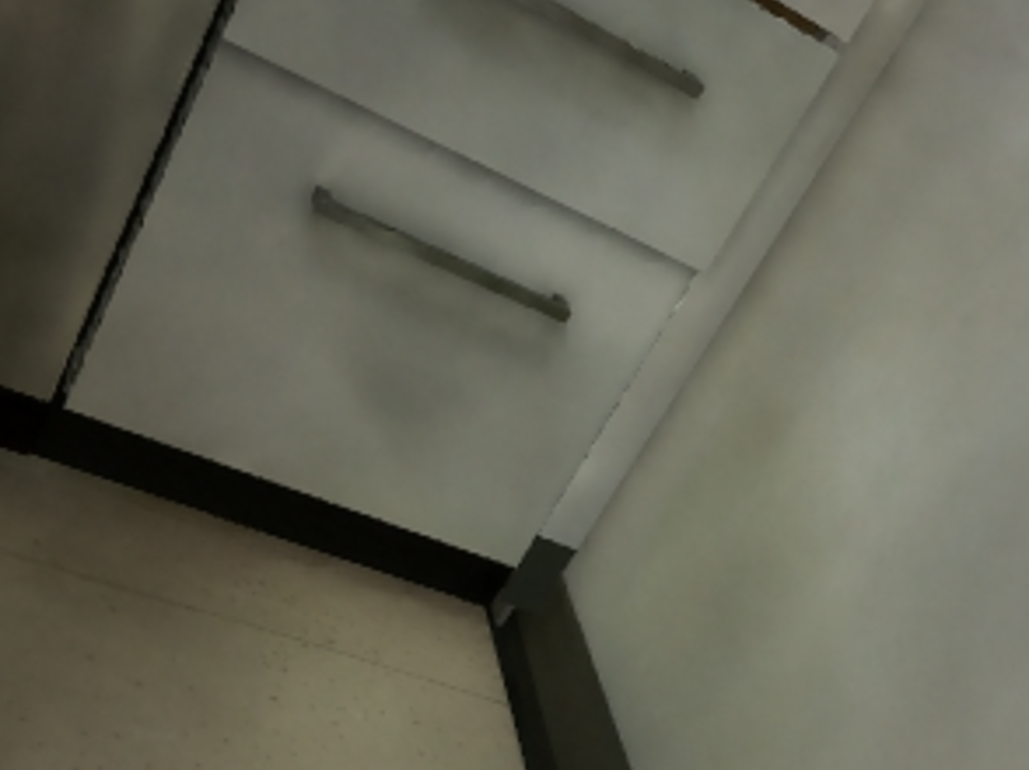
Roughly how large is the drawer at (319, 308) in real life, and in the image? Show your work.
Real size ≈ 44.2 cm
Edge pixels: (140, 221), (594, 442)
Size in the image = √((594 - 140)² + (442 - 221)²) = 505 px
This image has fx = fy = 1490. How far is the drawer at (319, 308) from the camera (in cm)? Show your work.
Depth = focal length · real size / size in the image = 1490 · 44.2 / 505 = 130.4 cm
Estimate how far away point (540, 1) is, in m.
1.129
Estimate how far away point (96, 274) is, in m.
1.214
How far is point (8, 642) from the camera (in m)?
1.152
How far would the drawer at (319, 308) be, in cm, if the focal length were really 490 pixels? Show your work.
Depth = focal length · real size / size in the image = 490 · 44.2 / 505 = 42.9 cm
